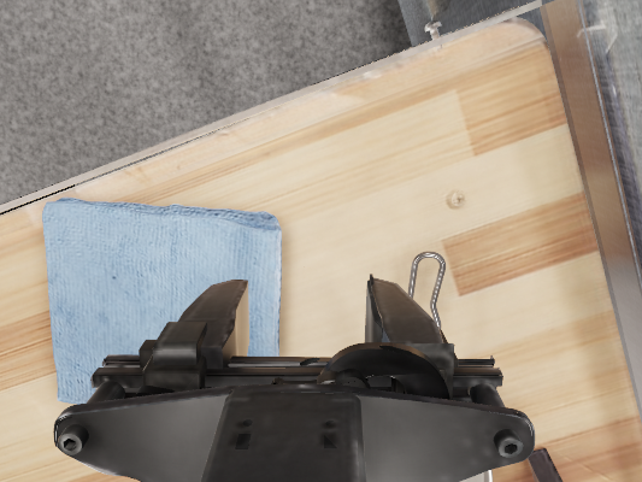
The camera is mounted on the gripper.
Between the spot at pixel 352,48 and the silver saucepan at 435,288, which is at greater depth?
spot at pixel 352,48

What's the spatial distance between the silver saucepan at 435,288 and the spot at pixel 101,75? (in millimetres) Digits only.
738

Estimate how far from the lens the spot at pixel 595,318 is. (in millimetres) Digits only.
262

How far does the camera sit from the spot at pixel 101,75? (in millimetres) Digits only.
812

I want to know how far the spot at pixel 557,313 is from the camera. (in millimetres) Digits only.
262

